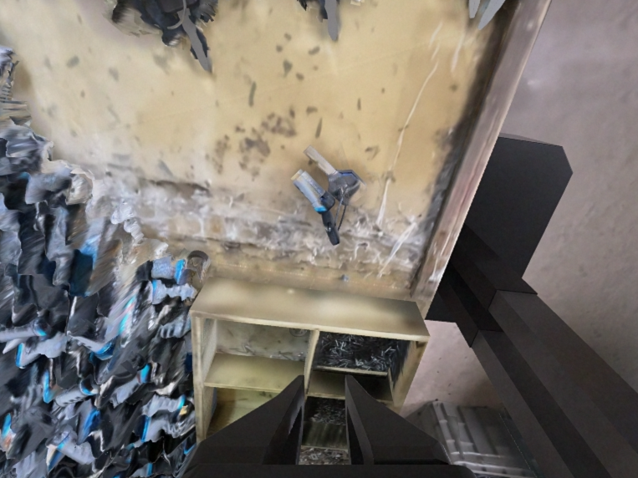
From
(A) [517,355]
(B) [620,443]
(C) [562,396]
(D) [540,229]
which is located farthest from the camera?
(D) [540,229]

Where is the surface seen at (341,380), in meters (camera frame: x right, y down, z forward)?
(0.023, 0.133, 0.287)

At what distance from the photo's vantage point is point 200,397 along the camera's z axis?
271 millimetres

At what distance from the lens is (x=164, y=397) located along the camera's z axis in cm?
27.4

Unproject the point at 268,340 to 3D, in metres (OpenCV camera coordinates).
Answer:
(-0.045, 0.095, 0.287)

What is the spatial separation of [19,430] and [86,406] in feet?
0.121

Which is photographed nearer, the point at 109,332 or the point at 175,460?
the point at 109,332

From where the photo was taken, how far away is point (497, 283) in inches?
21.87

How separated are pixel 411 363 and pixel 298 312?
0.102 m

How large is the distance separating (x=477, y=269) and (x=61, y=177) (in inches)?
25.21

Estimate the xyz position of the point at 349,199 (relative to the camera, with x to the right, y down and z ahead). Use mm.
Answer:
(24, -29, 221)

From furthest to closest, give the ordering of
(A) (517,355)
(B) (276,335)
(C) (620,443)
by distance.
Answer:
(A) (517,355) → (C) (620,443) → (B) (276,335)

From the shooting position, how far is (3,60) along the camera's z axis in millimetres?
190

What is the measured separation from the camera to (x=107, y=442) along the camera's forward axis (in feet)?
0.790

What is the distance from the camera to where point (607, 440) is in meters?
0.326

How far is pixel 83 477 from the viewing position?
24.2 centimetres

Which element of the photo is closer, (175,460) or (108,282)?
(108,282)

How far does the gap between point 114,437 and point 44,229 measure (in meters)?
0.164

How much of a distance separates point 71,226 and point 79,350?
0.093 meters

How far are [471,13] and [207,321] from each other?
0.276 metres

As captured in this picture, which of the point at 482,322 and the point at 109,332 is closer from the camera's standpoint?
the point at 109,332

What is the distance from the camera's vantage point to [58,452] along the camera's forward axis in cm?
23.3

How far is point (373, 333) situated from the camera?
233mm
